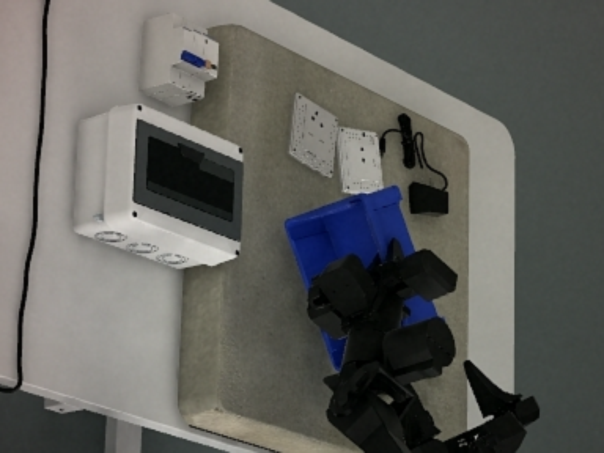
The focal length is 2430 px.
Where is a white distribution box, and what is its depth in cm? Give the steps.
Pixel: (139, 209)
Edges: (75, 181), (242, 190)
Size in pixels = √((242 − 75)² + (190 − 181)²) = 167 px
Actual size ≈ 20.6 cm
Depth = focal length × actual size / size in pixels = 2430 × 20.6 / 167 = 299.7 cm
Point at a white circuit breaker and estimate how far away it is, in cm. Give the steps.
Pixel: (165, 40)
Edges: (176, 105), (182, 17)
Size in pixels = √((182 − 176)² + (105 − 17)²) = 88 px
Actual size ≈ 10.7 cm
Depth = focal length × actual size / size in pixels = 2430 × 10.7 / 88 = 295.5 cm
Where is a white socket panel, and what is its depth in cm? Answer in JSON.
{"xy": [307, 143], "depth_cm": 305.1}
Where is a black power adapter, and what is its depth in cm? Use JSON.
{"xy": [433, 202], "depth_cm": 321.4}
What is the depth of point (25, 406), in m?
3.629
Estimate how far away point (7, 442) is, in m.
3.584
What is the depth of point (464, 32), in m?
4.788
